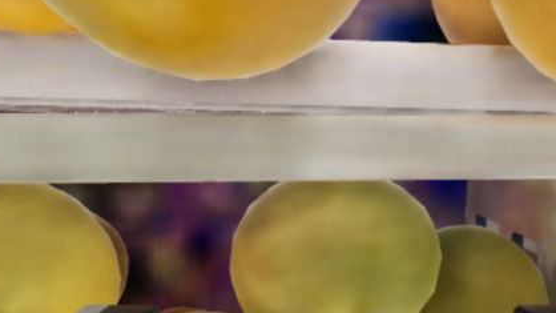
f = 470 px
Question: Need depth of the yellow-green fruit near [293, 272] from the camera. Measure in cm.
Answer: The depth is 12.6 cm.

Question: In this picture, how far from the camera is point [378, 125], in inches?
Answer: Its depth is about 4.1 in.

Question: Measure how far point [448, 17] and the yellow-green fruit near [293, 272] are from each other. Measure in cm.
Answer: ~7.9 cm

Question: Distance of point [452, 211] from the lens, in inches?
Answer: I'd say 9.9 in.

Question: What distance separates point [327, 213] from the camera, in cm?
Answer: It's about 12.9 cm away.

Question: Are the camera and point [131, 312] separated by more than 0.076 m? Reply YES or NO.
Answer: YES.

